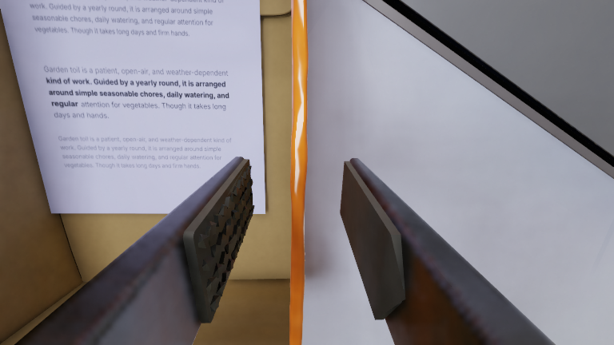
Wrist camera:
Which is closer to the camera if you compare the spot at (x=225, y=11) and the spot at (x=560, y=102)? Use a full sentence. Between the spot at (x=225, y=11) and the spot at (x=560, y=102), the one that comes first in depth is the spot at (x=225, y=11).
Need to know the nearer one: the spot at (x=348, y=168) or the spot at (x=596, y=184). Use a full sentence. Between the spot at (x=596, y=184) and the spot at (x=348, y=168), the nearer to the camera turns out to be the spot at (x=348, y=168).
So is the spot at (x=368, y=156) further from the camera than 30 cm, would you say? no
How far does the spot at (x=353, y=101) lie from the point of view of this shot? No need to be exact. Tell me briefly. The spot at (x=353, y=101) is at a depth of 22 cm.
